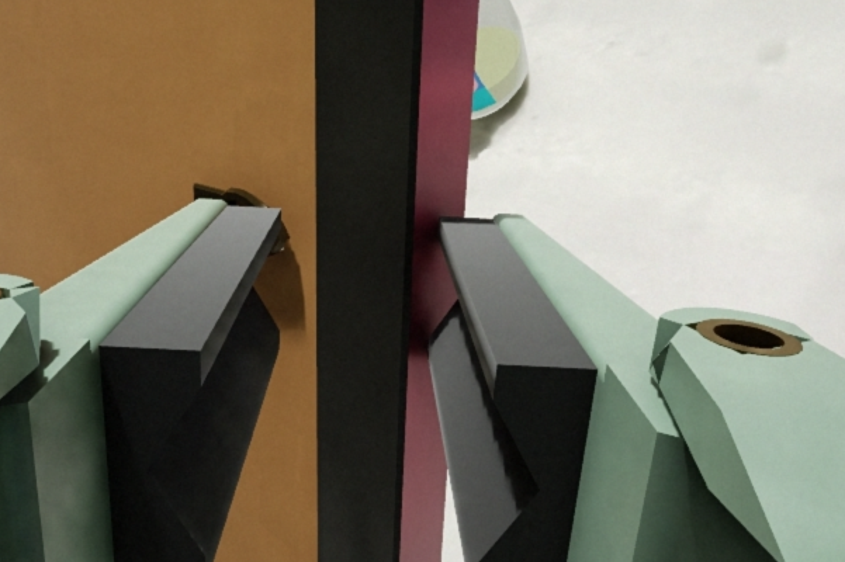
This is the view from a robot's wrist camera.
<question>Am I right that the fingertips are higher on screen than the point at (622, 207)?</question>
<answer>No</answer>
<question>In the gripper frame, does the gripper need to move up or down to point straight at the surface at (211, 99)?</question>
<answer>Up</answer>
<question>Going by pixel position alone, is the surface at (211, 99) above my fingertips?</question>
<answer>Yes</answer>
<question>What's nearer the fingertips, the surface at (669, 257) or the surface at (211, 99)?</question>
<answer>The surface at (211, 99)</answer>
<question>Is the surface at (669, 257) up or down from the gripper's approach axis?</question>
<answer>Down</answer>
